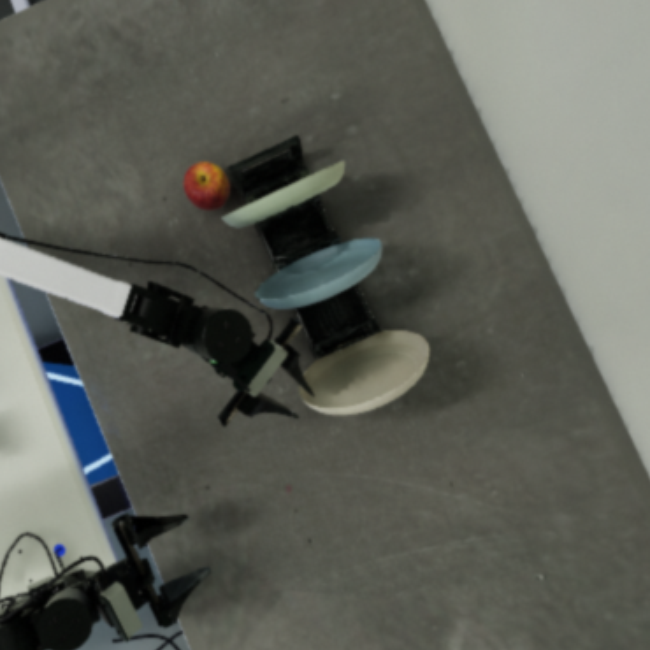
The nearer to the camera, of the blue plate located at x=361, y=253 and the spot at pixel x=619, y=241, is the spot at pixel x=619, y=241.
In this photo, of the green plate located at x=294, y=197 and the red apple located at x=202, y=194, the one closer to the camera is the green plate.
The spot at pixel x=141, y=4 is at a depth of 102.5 centimeters.
In this image, the depth of the spot at pixel x=603, y=157 is roughly 74.4 centimeters.
Between the red apple located at x=202, y=194 and the blue plate located at x=361, y=253, the distance is 26.0 centimeters.
